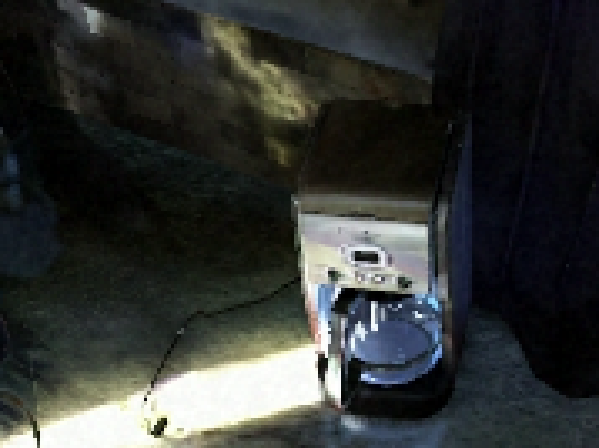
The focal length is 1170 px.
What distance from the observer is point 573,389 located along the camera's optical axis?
1546 mm

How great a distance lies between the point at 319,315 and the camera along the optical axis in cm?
154.9

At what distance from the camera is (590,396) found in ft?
5.080

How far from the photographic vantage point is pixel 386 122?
1.457 meters

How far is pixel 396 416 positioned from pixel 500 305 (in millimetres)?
246

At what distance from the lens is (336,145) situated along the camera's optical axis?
1.438 meters

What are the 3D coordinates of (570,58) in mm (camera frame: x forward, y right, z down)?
(1426, 332, -202)

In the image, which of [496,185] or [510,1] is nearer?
[510,1]

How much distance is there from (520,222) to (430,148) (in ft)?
0.952

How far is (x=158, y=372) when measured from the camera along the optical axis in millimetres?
1631

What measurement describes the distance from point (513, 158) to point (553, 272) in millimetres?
176

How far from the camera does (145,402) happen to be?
5.223ft

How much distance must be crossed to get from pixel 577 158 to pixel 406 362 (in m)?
0.342

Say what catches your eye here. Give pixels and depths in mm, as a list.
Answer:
- coffee maker (406,172): 1391 mm

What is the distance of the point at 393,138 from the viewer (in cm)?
143.4

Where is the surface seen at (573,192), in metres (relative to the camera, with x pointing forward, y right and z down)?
(1.496, 0.355, -0.041)
